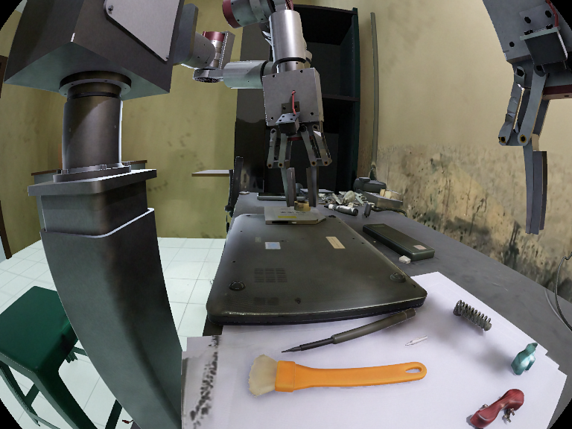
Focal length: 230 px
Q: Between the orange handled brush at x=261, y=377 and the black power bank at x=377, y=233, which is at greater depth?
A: The black power bank is deeper.
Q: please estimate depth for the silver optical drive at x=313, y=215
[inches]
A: Around 18.8 inches.
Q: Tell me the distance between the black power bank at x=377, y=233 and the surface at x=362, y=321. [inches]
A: Straight line: 10.2 inches.
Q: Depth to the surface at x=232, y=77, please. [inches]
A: Approximately 21.9 inches.
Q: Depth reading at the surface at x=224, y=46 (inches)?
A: 21.9 inches or so.
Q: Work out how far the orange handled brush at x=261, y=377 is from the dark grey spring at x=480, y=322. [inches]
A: Best guess: 8.5 inches.
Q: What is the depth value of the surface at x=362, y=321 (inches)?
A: 8.2 inches, roughly.
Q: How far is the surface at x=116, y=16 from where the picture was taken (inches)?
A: Looks like 6.1 inches.
